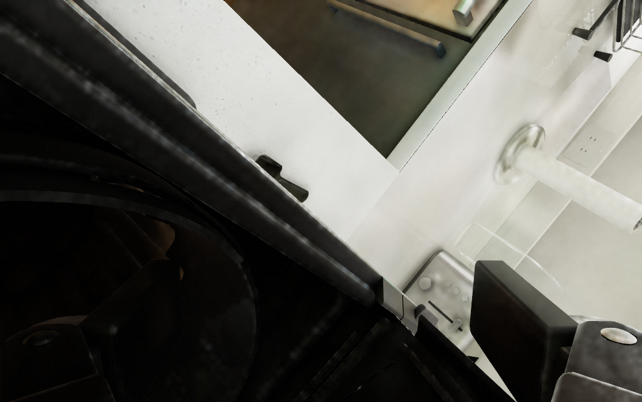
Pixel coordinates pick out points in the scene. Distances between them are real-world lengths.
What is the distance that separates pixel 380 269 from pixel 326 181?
0.348 metres

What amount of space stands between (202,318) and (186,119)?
9.8 centimetres

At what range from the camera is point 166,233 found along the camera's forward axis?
13.8cm

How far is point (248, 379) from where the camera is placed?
159 mm

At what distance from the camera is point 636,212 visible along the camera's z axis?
83.0 cm

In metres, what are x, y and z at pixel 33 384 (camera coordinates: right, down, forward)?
(-0.038, 0.025, 0.056)

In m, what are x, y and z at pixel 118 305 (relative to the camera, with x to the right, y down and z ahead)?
(-0.041, 0.021, 0.085)

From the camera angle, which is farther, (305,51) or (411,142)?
(305,51)

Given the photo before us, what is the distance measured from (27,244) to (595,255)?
129.2cm

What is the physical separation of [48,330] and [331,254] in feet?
0.225

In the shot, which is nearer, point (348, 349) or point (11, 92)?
point (11, 92)

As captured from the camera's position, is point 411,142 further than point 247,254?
Yes

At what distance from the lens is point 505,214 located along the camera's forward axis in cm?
122.8

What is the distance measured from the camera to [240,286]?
12.2cm

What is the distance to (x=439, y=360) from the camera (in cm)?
12.2

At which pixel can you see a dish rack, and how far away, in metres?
(625, 14), 0.917 metres

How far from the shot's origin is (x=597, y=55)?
0.997 m

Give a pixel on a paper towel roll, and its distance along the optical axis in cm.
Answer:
[516, 151], 99.6 cm

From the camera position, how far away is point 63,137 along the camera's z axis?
0.083 metres
